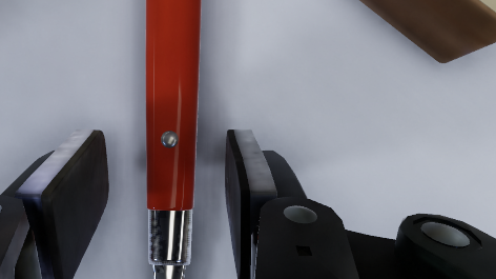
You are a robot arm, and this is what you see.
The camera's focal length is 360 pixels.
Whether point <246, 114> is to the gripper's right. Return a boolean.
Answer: True
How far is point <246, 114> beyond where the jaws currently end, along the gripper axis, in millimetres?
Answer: Around 16 millimetres forward.
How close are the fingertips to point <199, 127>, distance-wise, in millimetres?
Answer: approx 18 millimetres
